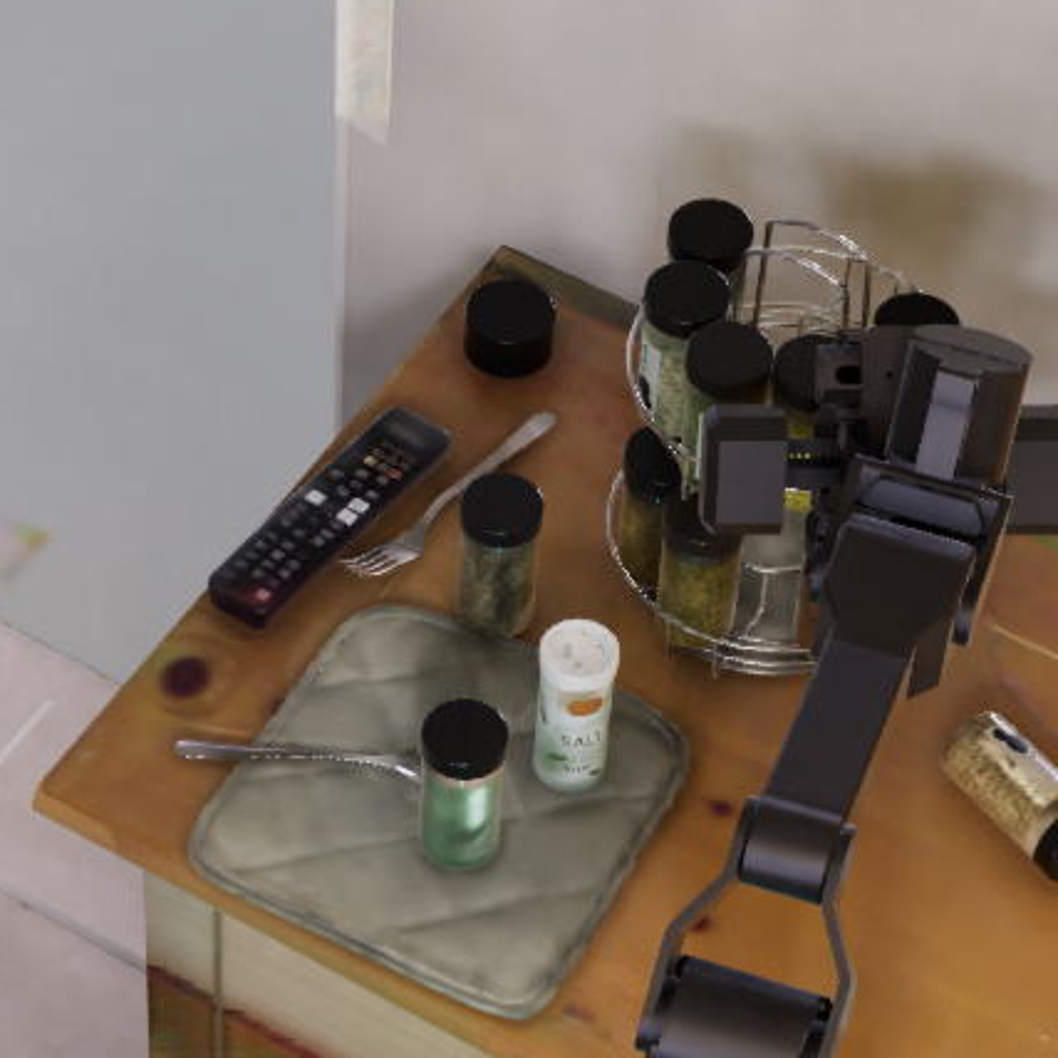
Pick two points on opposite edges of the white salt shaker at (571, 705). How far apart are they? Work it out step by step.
Real span: about 3.9 cm
Edge pixels: (538, 701), (611, 710)
Span in pixels = sqrt((611 - 538)^2 + (710 - 701)^2) = 74 px
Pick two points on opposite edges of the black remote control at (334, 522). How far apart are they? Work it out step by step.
Real span: about 4.3 cm
Edge pixels: (301, 488), (354, 543)
Span in pixels = sqrt((354 - 301)^2 + (543 - 488)^2) = 76 px
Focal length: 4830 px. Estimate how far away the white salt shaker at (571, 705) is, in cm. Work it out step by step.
Distance = focal length * real span / span in pixels = 4830 * 3.9 / 74 = 254.6 cm
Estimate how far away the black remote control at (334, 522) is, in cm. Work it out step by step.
Distance = focal length * real span / span in pixels = 4830 * 4.3 / 76 = 273.3 cm
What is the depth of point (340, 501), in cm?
265.8
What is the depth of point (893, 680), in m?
2.15
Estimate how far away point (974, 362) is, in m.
2.24
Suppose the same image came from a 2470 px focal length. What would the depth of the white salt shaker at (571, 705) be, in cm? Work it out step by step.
Distance = focal length * real span / span in pixels = 2470 * 3.9 / 74 = 130.2 cm
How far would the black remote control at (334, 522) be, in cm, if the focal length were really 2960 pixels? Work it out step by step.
Distance = focal length * real span / span in pixels = 2960 * 4.3 / 76 = 167.5 cm
